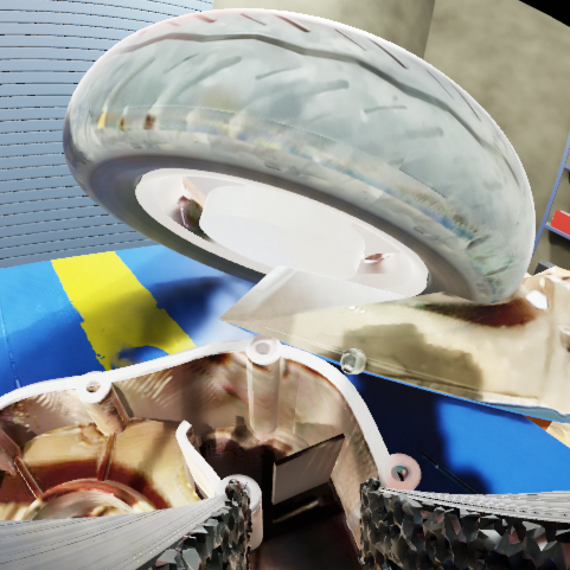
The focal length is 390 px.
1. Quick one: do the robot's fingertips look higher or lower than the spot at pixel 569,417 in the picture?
lower
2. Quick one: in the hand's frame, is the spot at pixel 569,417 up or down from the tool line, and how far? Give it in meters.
down by 0.032 m
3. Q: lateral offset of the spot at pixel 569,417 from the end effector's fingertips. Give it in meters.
right by 0.201 m
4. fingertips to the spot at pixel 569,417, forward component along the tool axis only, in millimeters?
128 mm
